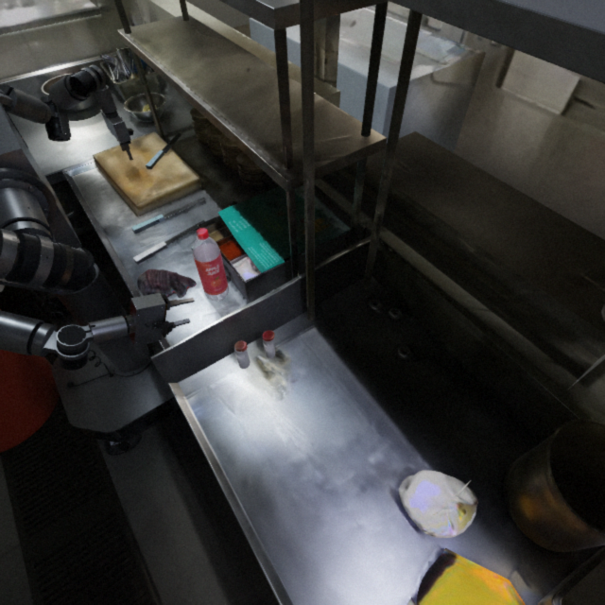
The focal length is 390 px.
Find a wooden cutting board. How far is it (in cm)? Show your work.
Pixel: (171, 187)
Opposite edges: (114, 186), (179, 157)
Size in the image = sqrt((179 - 114)**2 + (186 - 157)**2) = 71 px
Real size ~ 30.1 cm
Distance = focal length * real size / size in the image = 390 * 30.1 / 71 = 165.3 cm
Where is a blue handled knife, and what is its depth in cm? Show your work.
Pixel: (147, 222)
Opposite edges: (133, 230), (205, 198)
Size in the image = sqrt((205 - 133)**2 + (230 - 198)**2) = 79 px
Real size ~ 31.3 cm
Distance = focal length * real size / size in the image = 390 * 31.3 / 79 = 154.5 cm
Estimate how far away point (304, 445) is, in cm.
103.8
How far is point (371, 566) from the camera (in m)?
0.87
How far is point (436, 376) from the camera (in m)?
1.16
